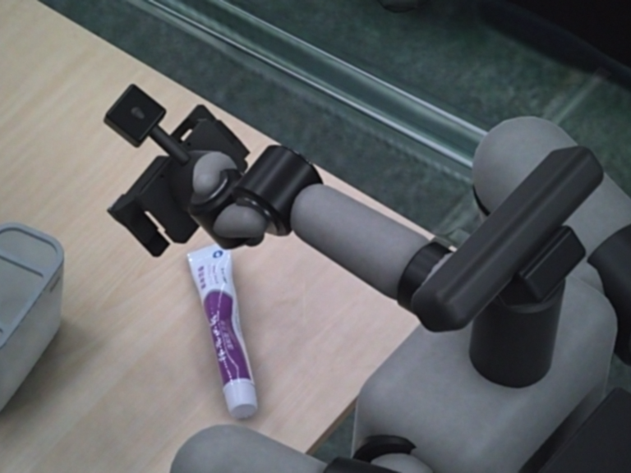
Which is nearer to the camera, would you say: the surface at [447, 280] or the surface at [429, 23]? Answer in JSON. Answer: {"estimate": "surface at [447, 280]"}
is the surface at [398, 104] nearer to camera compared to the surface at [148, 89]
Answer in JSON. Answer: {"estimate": false}
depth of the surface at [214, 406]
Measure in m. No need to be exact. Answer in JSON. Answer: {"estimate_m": 3.1}
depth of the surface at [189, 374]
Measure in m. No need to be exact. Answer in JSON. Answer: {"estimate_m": 3.2}
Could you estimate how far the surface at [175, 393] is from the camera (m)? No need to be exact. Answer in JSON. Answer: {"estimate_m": 3.2}
